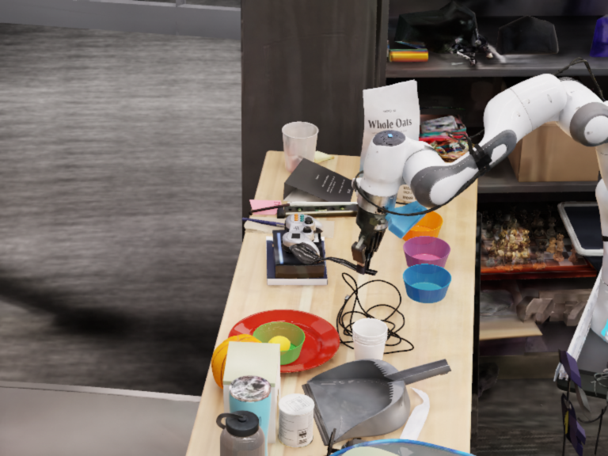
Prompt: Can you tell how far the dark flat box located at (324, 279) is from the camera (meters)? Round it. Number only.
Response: 4.1

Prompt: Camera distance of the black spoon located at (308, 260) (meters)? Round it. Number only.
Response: 3.9

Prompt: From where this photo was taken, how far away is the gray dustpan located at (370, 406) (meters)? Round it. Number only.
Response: 3.7

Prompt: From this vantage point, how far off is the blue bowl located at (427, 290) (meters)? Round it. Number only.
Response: 4.0

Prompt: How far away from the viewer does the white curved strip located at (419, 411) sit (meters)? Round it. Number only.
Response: 3.7

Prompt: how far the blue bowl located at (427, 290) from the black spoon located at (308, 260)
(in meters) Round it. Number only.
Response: 0.3

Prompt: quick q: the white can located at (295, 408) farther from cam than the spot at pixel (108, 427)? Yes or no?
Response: No

